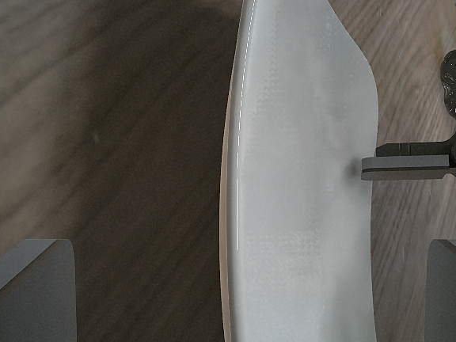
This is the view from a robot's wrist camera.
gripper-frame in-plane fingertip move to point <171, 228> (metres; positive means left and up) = 0.022, -0.010
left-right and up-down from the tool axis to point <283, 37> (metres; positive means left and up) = -0.014, 0.049
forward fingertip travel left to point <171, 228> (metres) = 0.104
